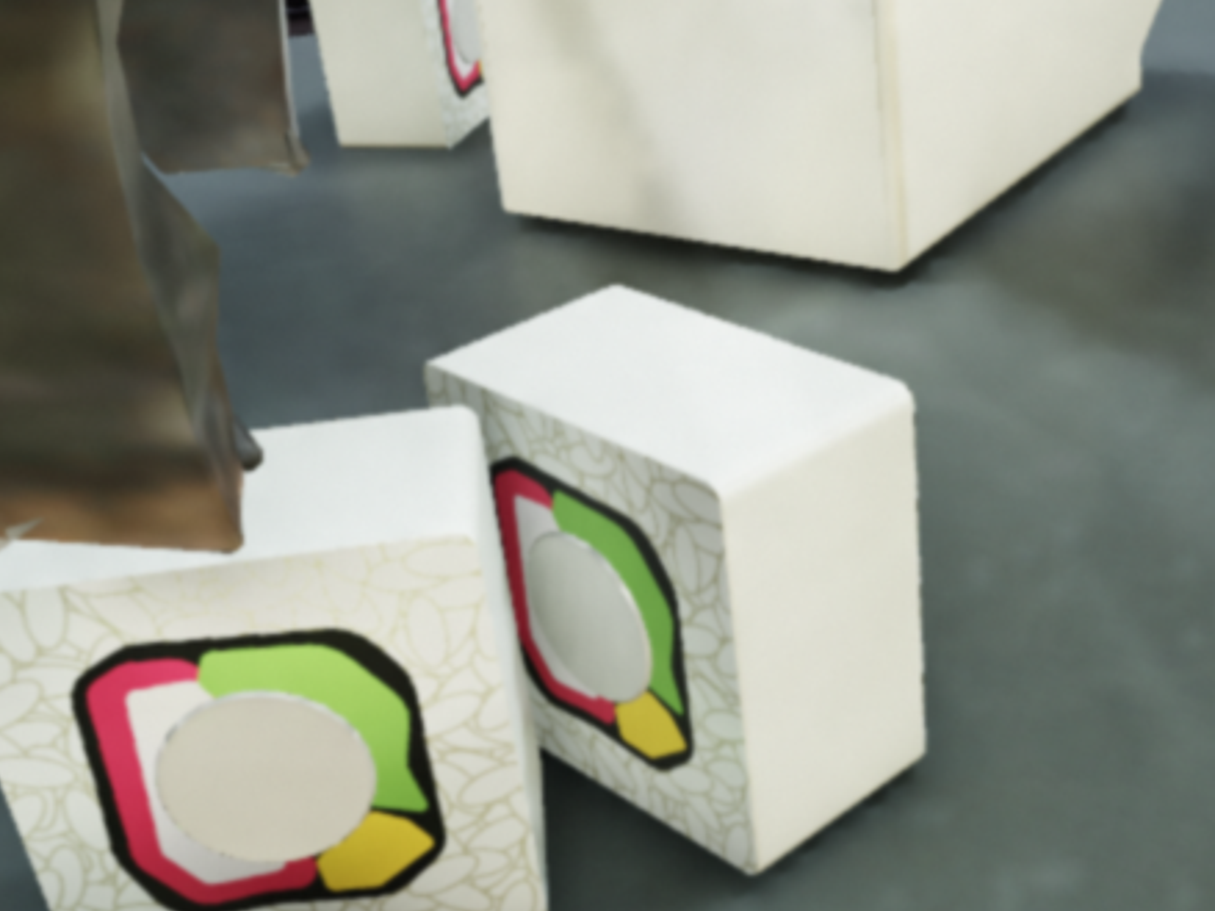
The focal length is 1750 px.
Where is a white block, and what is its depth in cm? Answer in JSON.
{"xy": [720, 472], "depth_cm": 12.8}
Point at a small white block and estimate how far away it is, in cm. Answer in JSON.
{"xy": [352, 801], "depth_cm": 13.3}
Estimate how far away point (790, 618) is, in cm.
13.7
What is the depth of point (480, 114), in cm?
33.3
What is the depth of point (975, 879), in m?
0.146
